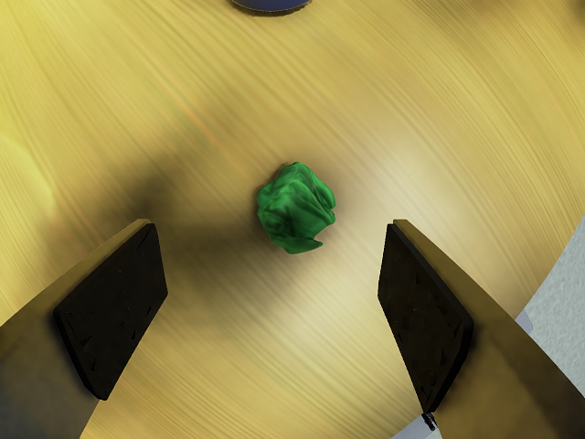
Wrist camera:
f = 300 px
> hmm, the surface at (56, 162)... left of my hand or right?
left
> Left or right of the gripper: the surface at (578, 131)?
right
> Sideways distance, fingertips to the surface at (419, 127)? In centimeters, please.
right 8.1 centimeters
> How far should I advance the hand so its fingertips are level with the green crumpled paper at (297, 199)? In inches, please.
2.5 inches
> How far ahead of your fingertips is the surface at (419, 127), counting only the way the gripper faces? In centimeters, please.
9.6 centimeters
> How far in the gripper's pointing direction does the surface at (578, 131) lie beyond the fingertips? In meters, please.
0.108 meters
